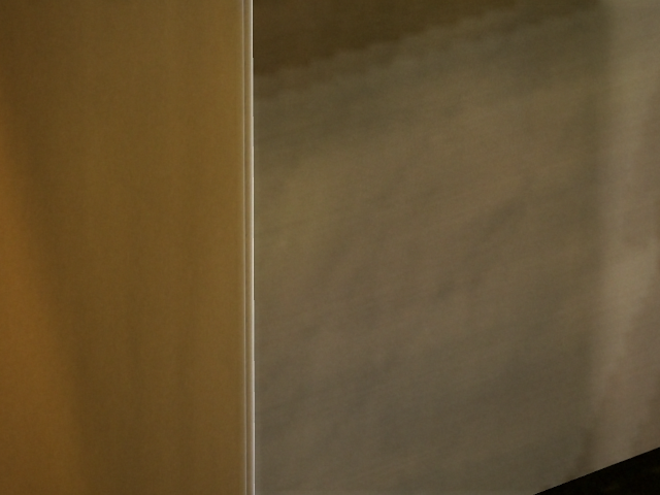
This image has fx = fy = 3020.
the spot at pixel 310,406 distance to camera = 104.7cm
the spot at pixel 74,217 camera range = 75.1cm
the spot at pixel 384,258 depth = 103.5cm
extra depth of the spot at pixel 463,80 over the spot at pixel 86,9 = 29.4cm
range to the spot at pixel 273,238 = 100.3cm
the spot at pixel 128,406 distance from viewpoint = 78.6cm
